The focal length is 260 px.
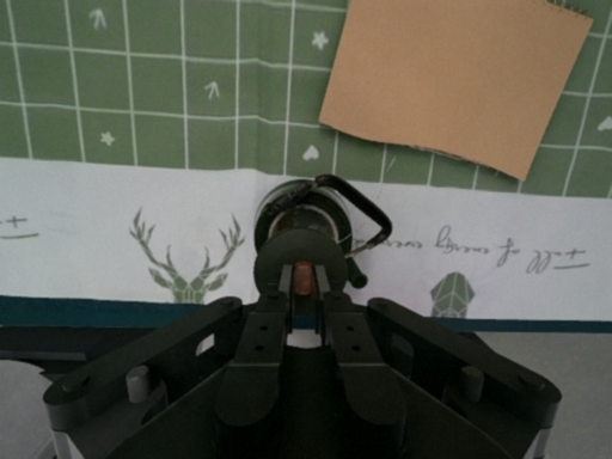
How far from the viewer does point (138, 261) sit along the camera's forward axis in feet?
0.89

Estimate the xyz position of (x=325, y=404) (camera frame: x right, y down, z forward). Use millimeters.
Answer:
(5, 41, 60)

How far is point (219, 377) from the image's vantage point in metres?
0.07

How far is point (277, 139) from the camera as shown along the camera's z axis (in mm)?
246

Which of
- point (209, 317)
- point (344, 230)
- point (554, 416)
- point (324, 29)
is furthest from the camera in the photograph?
point (324, 29)

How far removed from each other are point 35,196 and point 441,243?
0.41 m

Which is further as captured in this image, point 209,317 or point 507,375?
point 209,317

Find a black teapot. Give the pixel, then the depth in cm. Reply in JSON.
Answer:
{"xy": [274, 209], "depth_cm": 18.8}

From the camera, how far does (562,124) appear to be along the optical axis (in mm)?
248

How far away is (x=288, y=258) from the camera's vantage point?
0.15 meters

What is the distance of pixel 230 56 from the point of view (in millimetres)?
230

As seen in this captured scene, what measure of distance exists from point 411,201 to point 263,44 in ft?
0.66

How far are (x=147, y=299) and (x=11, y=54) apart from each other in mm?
251

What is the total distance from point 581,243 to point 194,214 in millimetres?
408

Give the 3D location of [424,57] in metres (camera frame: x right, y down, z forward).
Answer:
(0.103, -0.149, 0.224)

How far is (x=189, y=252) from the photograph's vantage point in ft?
0.88

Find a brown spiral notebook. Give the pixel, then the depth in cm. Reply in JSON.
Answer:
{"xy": [396, 92], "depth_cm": 22.9}

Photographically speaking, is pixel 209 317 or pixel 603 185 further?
pixel 603 185

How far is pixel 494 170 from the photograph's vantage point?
257 mm
